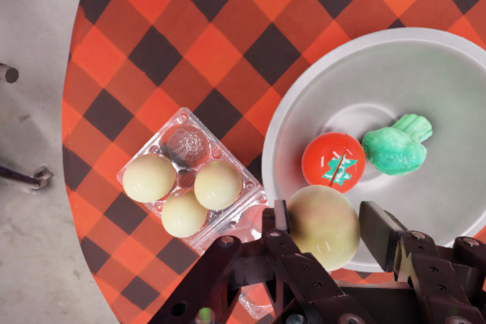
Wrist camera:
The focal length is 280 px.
[INFO] the egg near <152, 174> vs the green broccoli toy near <388, 140> gripper proximity: the green broccoli toy
[INFO] the red tomato toy near <348, 166> depth along approach from the gripper tips: 0.089 metres
[INFO] tool-frame planar TCP move to the red tomato toy near <348, 166>: right: 0.042 metres and up: 0.004 metres
